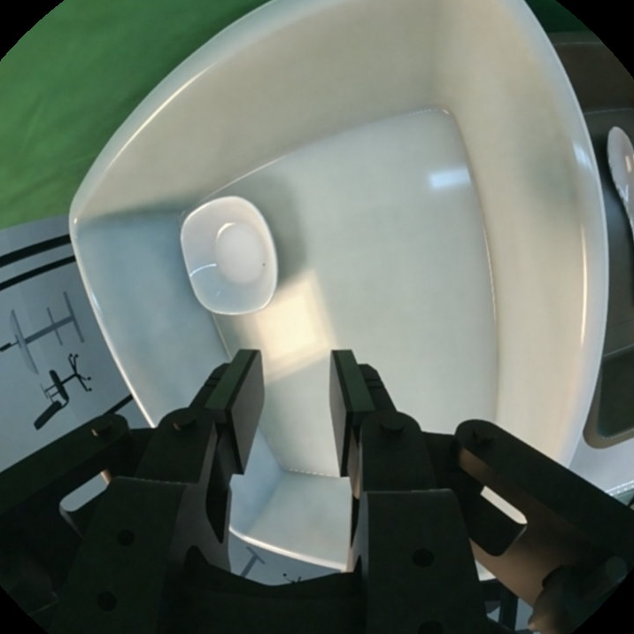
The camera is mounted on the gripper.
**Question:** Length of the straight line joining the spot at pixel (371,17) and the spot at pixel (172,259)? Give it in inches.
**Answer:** Approximately 12.7 inches.

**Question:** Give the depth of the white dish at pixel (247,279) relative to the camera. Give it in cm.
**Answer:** Approximately 30.9 centimeters.

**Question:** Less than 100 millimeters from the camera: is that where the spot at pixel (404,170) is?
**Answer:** No.

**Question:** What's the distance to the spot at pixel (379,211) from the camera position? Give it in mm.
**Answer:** Approximately 234 millimeters.

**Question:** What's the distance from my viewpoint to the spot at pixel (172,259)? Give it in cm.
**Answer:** Approximately 31.3 centimeters.

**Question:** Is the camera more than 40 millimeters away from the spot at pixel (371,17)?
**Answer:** Yes.

